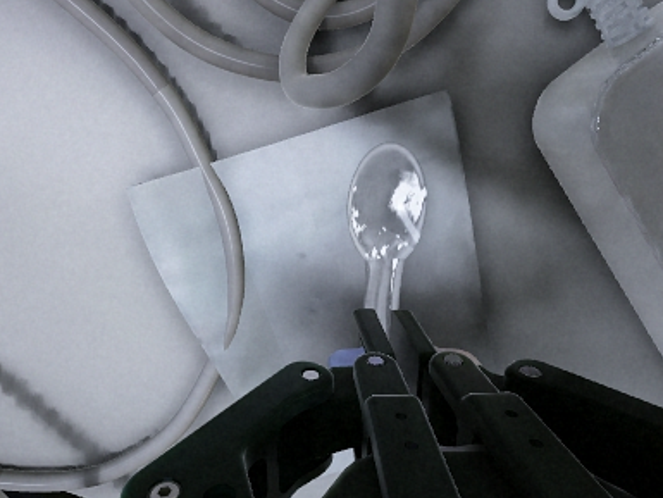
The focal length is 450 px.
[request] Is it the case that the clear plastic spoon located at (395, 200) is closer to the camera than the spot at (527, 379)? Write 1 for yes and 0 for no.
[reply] 0
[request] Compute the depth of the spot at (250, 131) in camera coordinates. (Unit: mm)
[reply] It's about 169 millimetres away.
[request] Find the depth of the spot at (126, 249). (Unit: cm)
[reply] Approximately 17.5 centimetres.
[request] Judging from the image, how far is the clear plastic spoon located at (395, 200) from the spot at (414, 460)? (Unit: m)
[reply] Best guess: 0.094 metres.
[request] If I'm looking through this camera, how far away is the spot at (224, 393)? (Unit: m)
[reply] It's about 0.197 metres away.
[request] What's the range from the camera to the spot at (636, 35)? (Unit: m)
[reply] Close to 0.155 metres.
